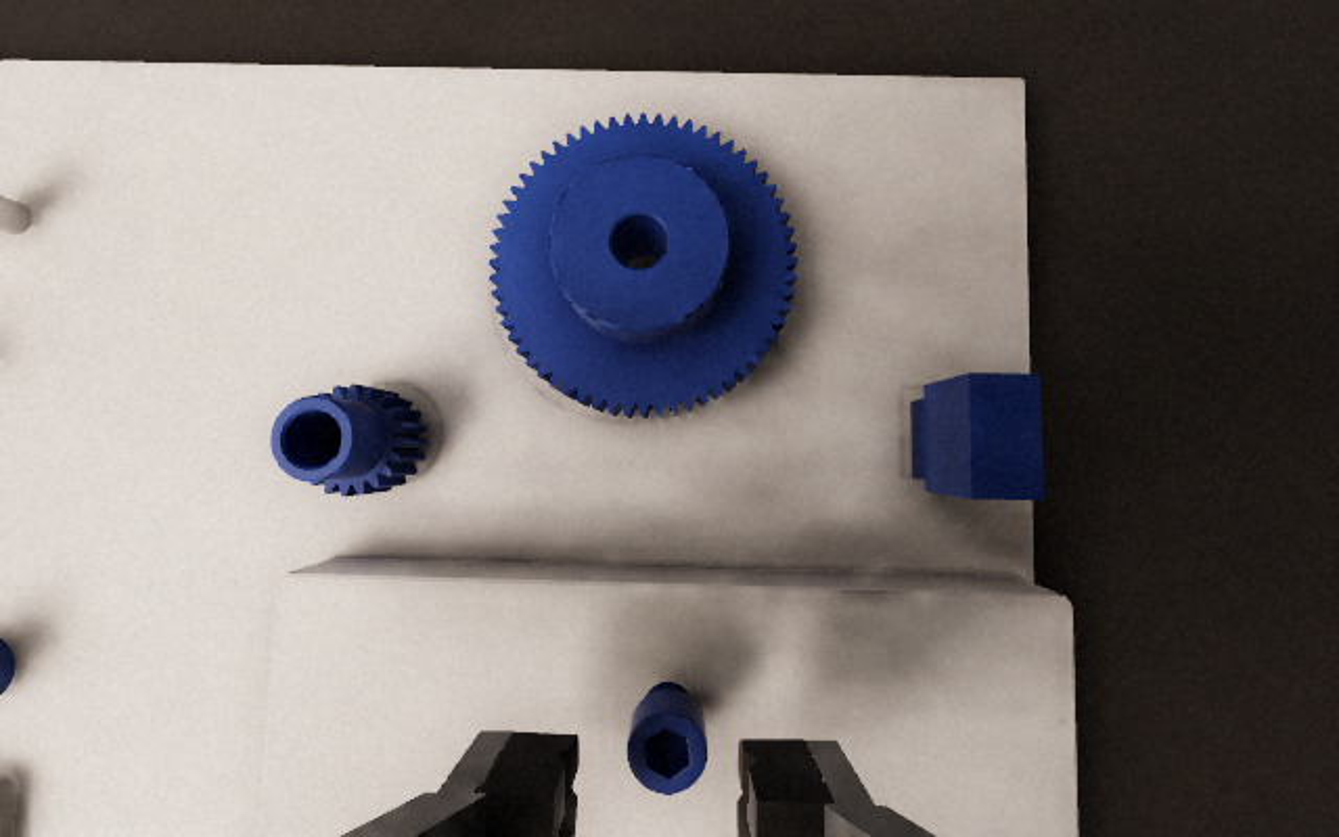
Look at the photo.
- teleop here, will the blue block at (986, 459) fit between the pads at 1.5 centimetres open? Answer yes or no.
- no
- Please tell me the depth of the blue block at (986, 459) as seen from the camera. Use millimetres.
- around 86 millimetres
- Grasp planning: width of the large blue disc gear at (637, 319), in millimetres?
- around 62 millimetres
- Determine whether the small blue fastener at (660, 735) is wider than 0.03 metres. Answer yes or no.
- no
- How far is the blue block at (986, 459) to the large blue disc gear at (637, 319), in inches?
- around 2.5 inches
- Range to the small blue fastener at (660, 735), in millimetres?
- around 86 millimetres
